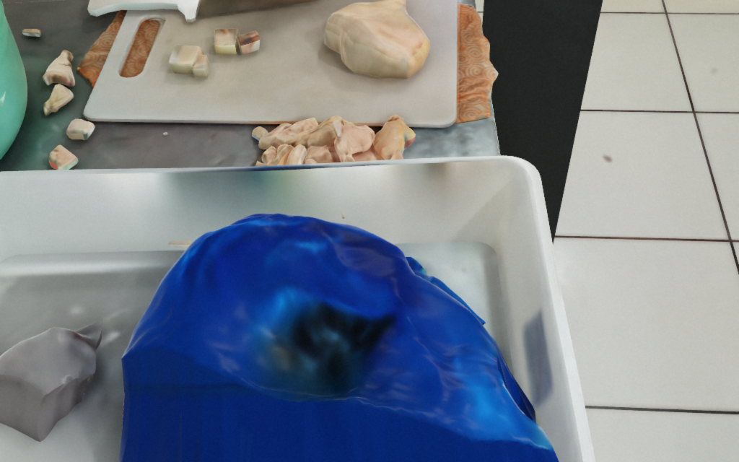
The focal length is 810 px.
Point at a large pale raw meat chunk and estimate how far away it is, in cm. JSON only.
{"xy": [399, 42], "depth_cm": 80.3}
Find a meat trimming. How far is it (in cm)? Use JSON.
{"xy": [362, 143], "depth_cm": 71.8}
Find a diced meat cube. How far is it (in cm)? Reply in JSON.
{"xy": [221, 45], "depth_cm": 83.8}
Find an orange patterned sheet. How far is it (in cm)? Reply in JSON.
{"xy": [468, 90], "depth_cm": 80.2}
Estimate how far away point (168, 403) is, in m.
0.52
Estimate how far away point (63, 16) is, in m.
0.92
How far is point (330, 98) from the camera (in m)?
0.80
